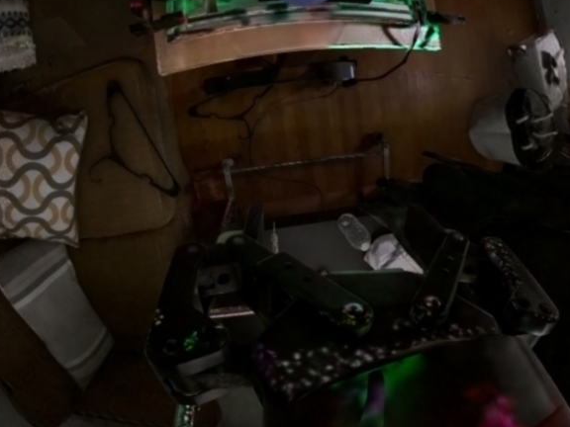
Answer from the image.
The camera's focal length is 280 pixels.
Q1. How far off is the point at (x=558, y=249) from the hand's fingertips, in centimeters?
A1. Approximately 44.0 cm

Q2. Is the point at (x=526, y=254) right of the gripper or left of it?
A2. Right

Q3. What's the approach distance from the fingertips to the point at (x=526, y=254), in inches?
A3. Approximately 5.3 in

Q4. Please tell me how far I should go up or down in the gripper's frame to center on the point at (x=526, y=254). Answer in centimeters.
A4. Down by 14.9 cm

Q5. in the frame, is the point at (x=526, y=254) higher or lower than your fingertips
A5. Lower

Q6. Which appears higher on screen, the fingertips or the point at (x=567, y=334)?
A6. The fingertips

